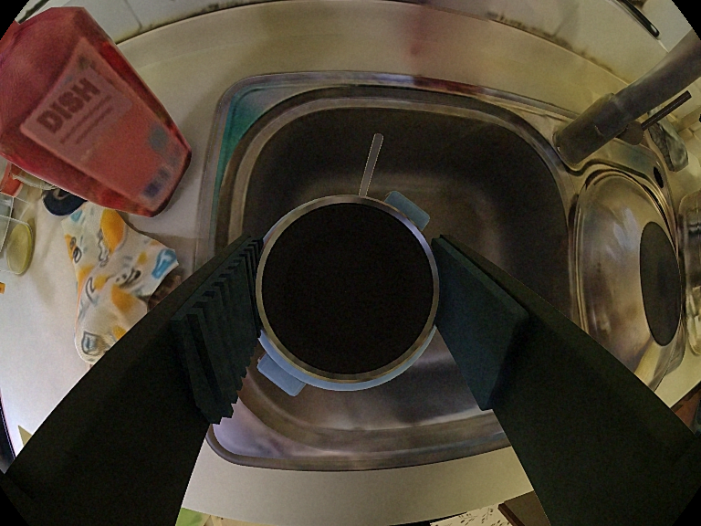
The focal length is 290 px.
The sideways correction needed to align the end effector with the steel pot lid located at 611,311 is 272 millimetres to the right.
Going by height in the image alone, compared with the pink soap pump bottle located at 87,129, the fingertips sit lower.
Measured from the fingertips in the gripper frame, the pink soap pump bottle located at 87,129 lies 167 millimetres to the left, 74 millimetres up and 68 millimetres forward.
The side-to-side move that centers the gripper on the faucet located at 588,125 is 261 millimetres to the right.
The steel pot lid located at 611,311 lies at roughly 204 millimetres from the camera.
